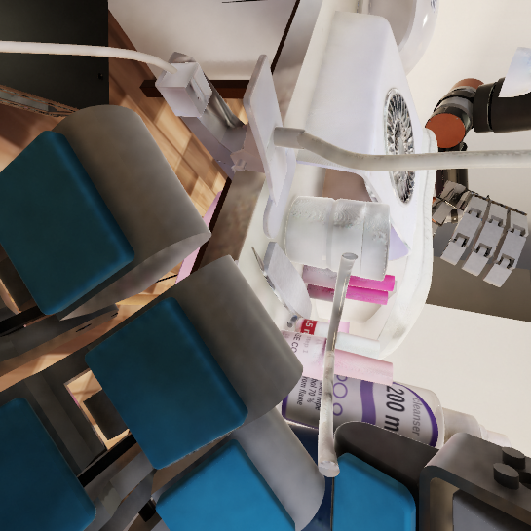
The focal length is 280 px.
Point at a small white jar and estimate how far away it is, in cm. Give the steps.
Pixel: (328, 231)
Endpoints: (285, 231), (362, 238)
Size in pixels = sqrt((362 - 285)**2 + (238 - 231)**2) = 77 px
Actual size ~ 5.1 cm
Depth = focal length * actual size / size in pixels = 280 * 5.1 / 77 = 18.5 cm
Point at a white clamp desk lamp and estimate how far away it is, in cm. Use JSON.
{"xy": [278, 161], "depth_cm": 14.2}
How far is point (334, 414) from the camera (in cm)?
20.2
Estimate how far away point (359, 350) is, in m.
0.256
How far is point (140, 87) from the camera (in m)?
0.947
